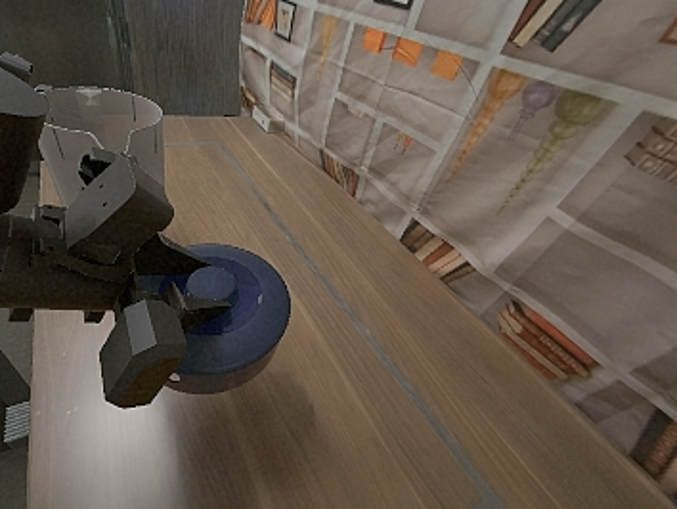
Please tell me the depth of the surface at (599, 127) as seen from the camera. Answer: 20.3 in
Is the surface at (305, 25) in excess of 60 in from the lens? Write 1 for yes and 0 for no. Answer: 0
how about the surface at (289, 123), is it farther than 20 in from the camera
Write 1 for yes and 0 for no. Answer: 1
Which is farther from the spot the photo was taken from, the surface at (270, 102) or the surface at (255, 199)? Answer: The surface at (270, 102)
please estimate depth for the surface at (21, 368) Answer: 40.3 in
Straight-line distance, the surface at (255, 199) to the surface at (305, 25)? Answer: 20.3 in
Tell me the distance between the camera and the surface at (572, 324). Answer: 23.4 in
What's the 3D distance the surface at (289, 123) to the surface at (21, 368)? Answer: 54.1 in
